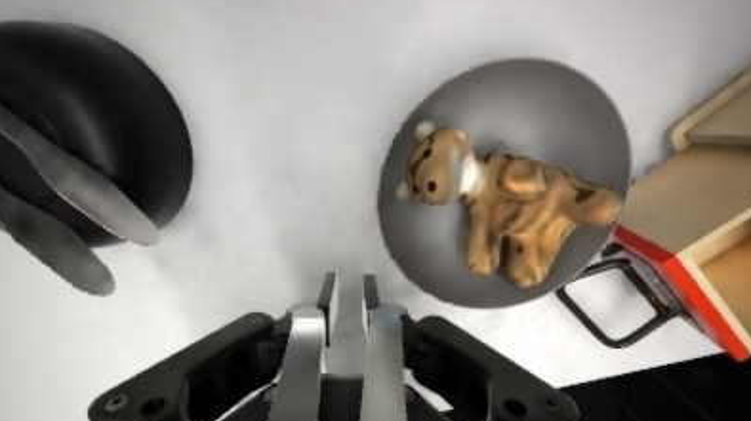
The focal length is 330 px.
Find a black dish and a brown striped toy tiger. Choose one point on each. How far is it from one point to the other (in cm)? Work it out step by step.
Black dish: pixel (103, 107), depth ≈ 21.0 cm
Brown striped toy tiger: pixel (546, 220), depth ≈ 23.9 cm
Gap across the image ≈ 30.5 cm
Depth gap = 23.9 - 21.0 = 2.9 cm
Distance = sqrt(gap across the image^2 + depth gap^2) = sqrt(30.5^2 + 2.9^2) = 30.6 cm
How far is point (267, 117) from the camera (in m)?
0.263
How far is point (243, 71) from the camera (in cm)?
25.2
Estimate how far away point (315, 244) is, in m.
0.303
